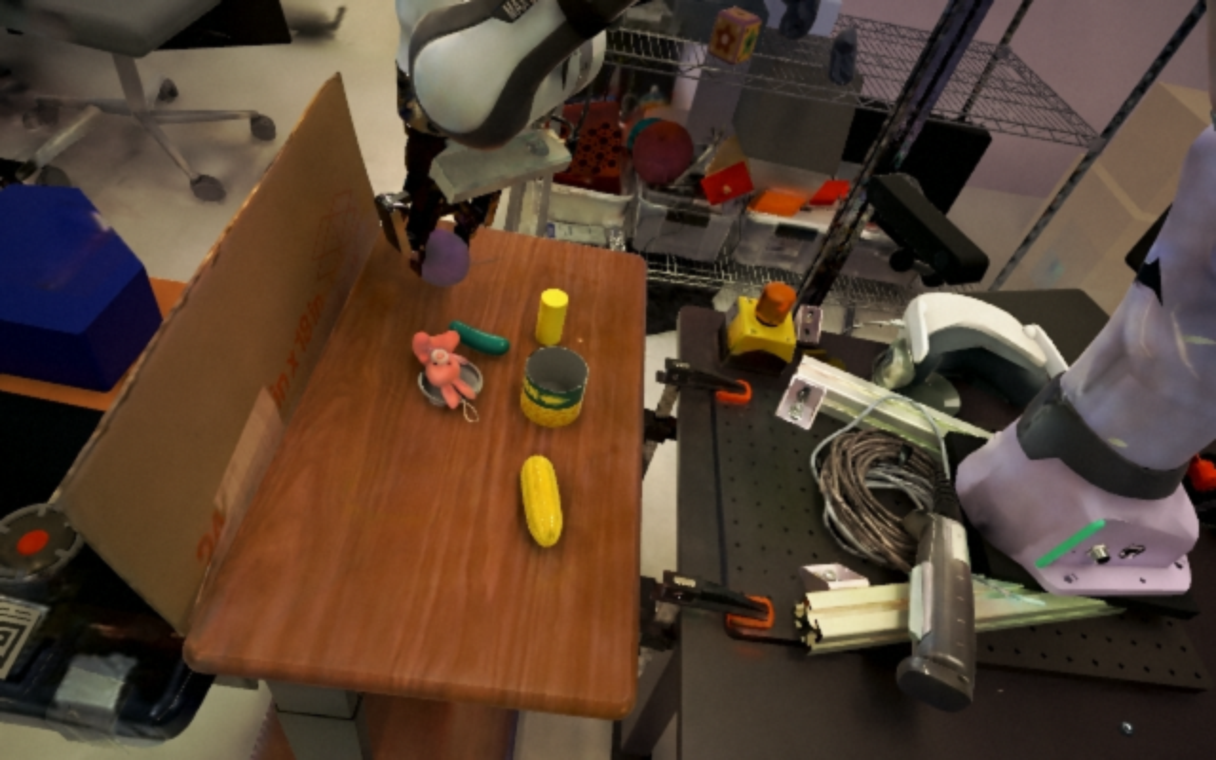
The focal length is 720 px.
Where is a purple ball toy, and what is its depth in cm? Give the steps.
Position in the image: (441, 246)
Edges: (440, 286), (454, 232)
Size in the image = sqrt((454 - 440)^2 + (286 - 232)^2) = 56 px
True size: about 6.1 cm
Distance from the camera = focal length * true size / size in the image = 720 * 6.1 / 56 = 78.4 cm
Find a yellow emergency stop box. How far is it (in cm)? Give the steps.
Position in the image: (764, 325)
Edges: (718, 329), (793, 329)
Size in the image = 793 - 718 = 75 px
True size: about 9.2 cm
Distance from the camera = focal length * true size / size in the image = 720 * 9.2 / 75 = 88.3 cm
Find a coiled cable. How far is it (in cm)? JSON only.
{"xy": [884, 536], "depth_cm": 66.9}
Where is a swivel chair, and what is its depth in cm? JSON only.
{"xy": [76, 19], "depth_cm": 170.7}
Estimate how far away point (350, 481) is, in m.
0.66
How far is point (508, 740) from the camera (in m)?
1.18
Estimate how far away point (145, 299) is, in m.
0.88
